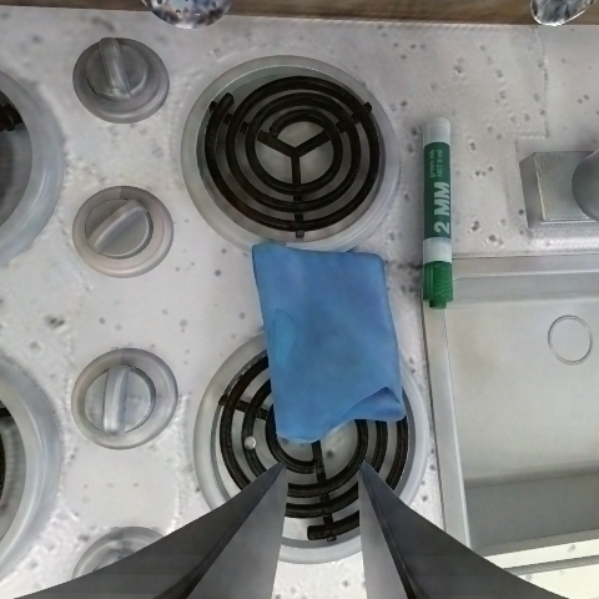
Distance from the fingertips to the spot at column 458, row 311: nine inches.
The green marker near column 438, row 231 is located seven inches from the end effector's fingertips.
The left-right offset of the stove knob near column 121, row 238 with respect to the end effector is five inches left.
Relative to the fingertips, the closer of the blue cloth near column 327, row 295 and the spot at column 431, row 310 is the blue cloth near column 327, row 295.
